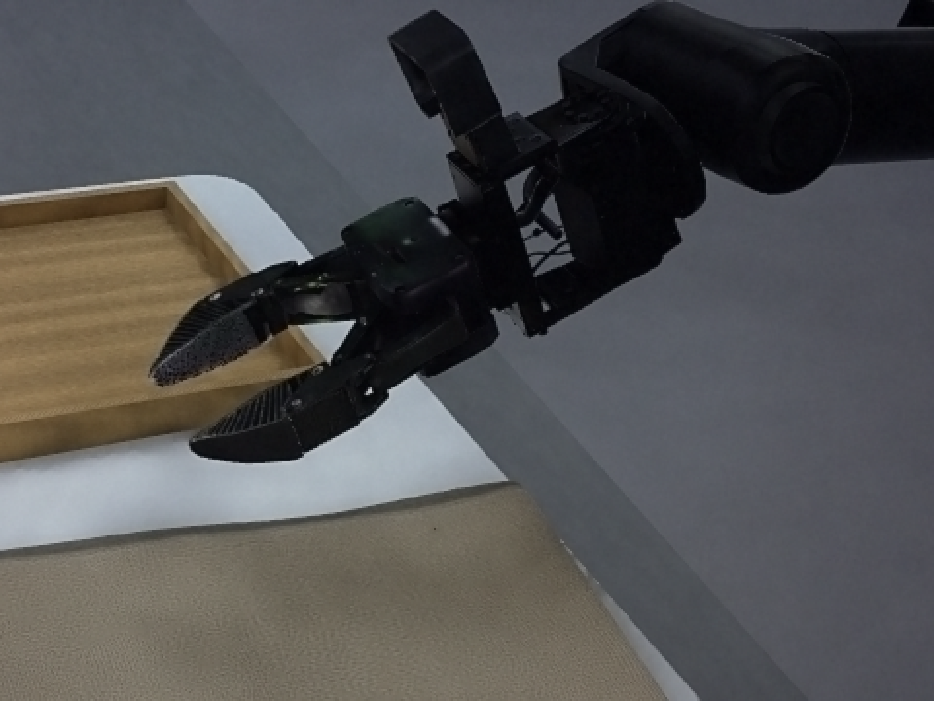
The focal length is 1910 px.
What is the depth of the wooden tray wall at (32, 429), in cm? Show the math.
Physical span: about 2.7 cm
Opposite edges: (30, 410), (37, 457)
Span in pixels = sqrt((37 - 30)^2 + (457 - 410)^2) = 48 px
Depth = focal length * physical span / span in pixels = 1910 * 2.7 / 48 = 107.4 cm
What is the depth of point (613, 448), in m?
2.567
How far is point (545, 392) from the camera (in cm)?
267.4
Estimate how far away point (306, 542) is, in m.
0.991
